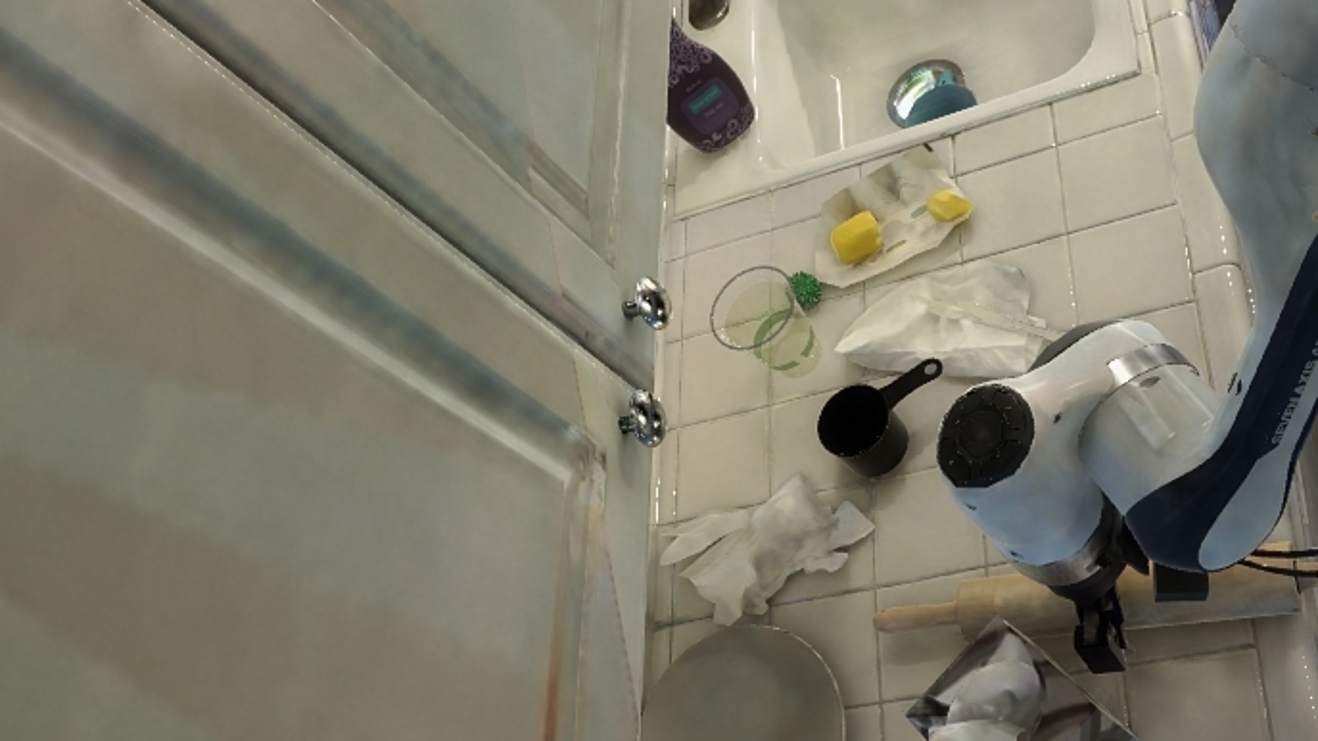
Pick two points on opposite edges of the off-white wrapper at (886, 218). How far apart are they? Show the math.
Physical size ≈ 16.7 cm
Edge pixels: (815, 258), (952, 182)
Apparent size = √((952 − 815)² + (258 − 182)²) = 157 px
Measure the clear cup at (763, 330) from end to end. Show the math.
Physical size ≈ 12.1 cm
Edge pixels: (737, 274), (785, 377)
Apparent size = √((785 − 737)² + (377 − 274)²) = 114 px
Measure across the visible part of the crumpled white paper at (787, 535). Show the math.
Physical size ≈ 17.4 cm
Edge pixels: (693, 583), (851, 504)
Apparent size = √((851 − 693)² + (583 − 504)²) = 177 px
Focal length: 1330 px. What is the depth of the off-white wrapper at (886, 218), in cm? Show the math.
Distance from the camera = focal length × physical size ÷ apparent size = 1330 × 16.7 ÷ 157 = 141.5 cm
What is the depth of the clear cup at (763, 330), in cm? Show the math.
Distance from the camera = focal length × physical size ÷ apparent size = 1330 × 12.1 ÷ 114 = 141.2 cm
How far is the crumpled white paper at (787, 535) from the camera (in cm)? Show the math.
Distance from the camera = focal length × physical size ÷ apparent size = 1330 × 17.4 ÷ 177 = 130.7 cm
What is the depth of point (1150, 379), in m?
0.839
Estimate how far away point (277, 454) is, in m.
0.524
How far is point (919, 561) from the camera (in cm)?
124.4
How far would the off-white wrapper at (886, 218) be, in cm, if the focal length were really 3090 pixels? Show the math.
Distance from the camera = focal length × physical size ÷ apparent size = 3090 × 16.7 ÷ 157 = 328.7 cm
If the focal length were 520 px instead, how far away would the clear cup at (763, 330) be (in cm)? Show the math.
Distance from the camera = focal length × physical size ÷ apparent size = 520 × 12.1 ÷ 114 = 55.2 cm
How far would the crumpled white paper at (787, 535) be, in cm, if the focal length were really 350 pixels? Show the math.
Distance from the camera = focal length × physical size ÷ apparent size = 350 × 17.4 ÷ 177 = 34.4 cm
